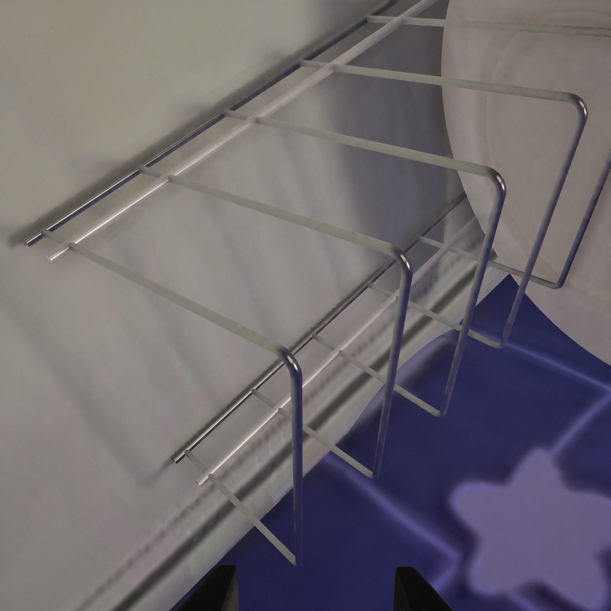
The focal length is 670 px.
[request] The metal wire plate rack located at x=166, y=179 closer than 45 centimeters to the lens?
A. Yes
B. No
[reply] A
[request] I'm wondering how far the spot at x=383, y=34 is from the metal wire plate rack located at x=166, y=179.
A. 4.7 centimeters
B. 20.5 centimeters
C. 9.8 centimeters
[reply] C
[request] From the spot at x=543, y=271, how far is the spot at x=567, y=252?
A. 3.5 centimeters
B. 6.3 centimeters
C. 11.4 centimeters
D. 1.9 centimeters
[reply] D
[request] For this image, determine the depth of the spot at x=383, y=34.
A. 13.5 centimeters
B. 23.7 centimeters
[reply] B
